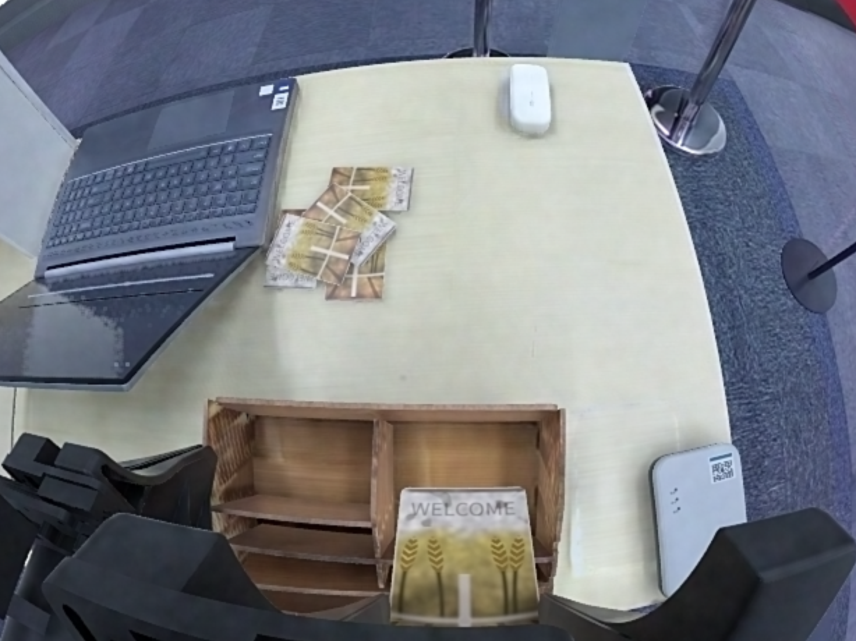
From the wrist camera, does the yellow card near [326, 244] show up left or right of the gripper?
left
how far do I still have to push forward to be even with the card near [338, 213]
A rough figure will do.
32 centimetres
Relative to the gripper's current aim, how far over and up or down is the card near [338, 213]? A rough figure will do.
left 12 centimetres and up 12 centimetres
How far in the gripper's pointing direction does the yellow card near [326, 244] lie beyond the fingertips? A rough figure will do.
30 centimetres
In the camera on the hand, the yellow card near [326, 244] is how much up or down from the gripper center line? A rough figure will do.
up 10 centimetres
